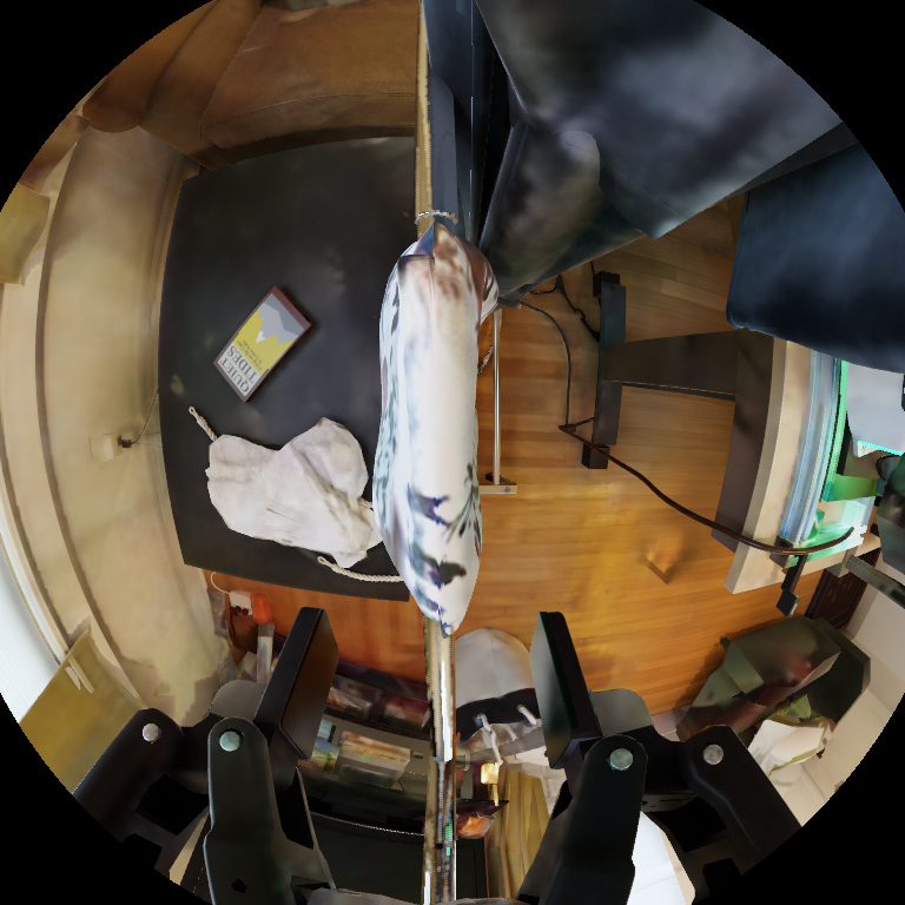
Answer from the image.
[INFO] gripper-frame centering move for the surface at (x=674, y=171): Right by 7.8 cm, up by 13.9 cm.
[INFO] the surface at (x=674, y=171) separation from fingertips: 16.2 cm.
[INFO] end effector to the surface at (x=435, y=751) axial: 5.0 cm.
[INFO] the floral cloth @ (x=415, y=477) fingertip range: 7.6 cm.
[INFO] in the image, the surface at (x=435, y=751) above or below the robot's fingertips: Below.
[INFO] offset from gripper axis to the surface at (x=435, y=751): Left by 0.8 cm, down by 22.3 cm.
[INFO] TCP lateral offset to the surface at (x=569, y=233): Right by 7.3 cm.
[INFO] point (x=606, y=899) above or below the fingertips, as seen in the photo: Below.
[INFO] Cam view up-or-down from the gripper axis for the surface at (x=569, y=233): Up.
